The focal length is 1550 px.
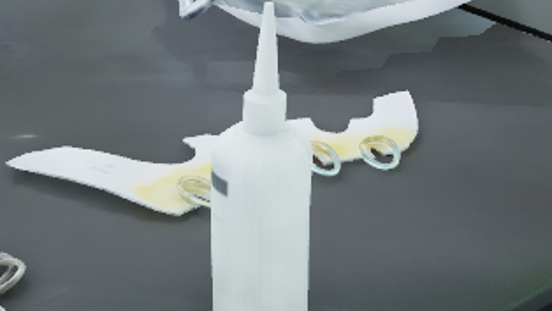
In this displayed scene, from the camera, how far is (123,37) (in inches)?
37.09

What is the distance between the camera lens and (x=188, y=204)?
74.0 cm

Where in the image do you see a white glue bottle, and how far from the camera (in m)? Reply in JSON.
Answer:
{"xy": [254, 282], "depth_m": 0.611}

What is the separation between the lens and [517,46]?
94.9cm

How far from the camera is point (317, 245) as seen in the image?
715mm

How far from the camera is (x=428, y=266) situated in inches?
27.55

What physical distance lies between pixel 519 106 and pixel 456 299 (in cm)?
22.0

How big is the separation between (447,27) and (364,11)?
11.0 cm

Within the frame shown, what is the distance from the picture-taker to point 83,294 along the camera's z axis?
669 mm

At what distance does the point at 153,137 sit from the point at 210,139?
0.104 feet

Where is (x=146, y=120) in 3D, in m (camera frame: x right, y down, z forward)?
(-0.069, -0.019, 0.834)

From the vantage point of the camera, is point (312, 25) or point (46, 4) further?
point (46, 4)

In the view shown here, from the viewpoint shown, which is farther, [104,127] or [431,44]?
[431,44]

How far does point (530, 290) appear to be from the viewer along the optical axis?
68.3cm

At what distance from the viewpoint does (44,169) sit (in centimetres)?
75.8

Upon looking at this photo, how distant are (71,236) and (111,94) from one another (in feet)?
0.544

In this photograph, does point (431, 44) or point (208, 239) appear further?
point (431, 44)

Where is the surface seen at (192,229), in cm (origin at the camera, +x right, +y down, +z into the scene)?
(-3.9, 3.5, 72.5)
